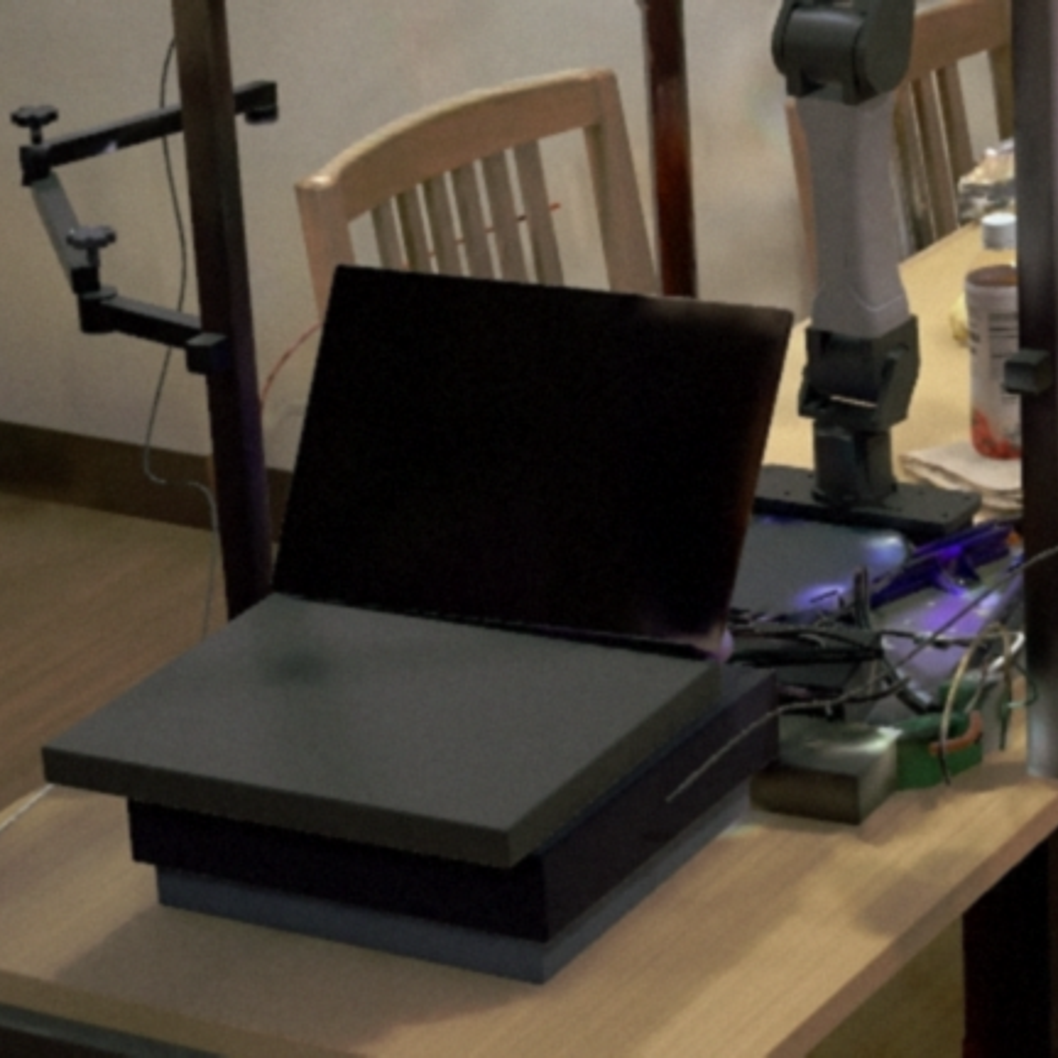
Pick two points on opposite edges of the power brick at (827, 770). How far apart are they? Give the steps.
Physical span ≈ 9.5 cm
Edges: (769, 762), (896, 780)
Apparent span = √((896 − 769)² + (780 − 762)²) = 128 px
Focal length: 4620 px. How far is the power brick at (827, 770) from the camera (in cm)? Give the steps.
Distance = focal length × physical span / apparent span = 4620 × 9.5 / 128 = 342.9 cm
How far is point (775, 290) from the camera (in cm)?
544.5
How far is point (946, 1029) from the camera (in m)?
4.633
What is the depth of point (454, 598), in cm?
327.8
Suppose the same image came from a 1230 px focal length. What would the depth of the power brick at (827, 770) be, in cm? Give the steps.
Distance = focal length × physical span / apparent span = 1230 × 9.5 / 128 = 91.3 cm
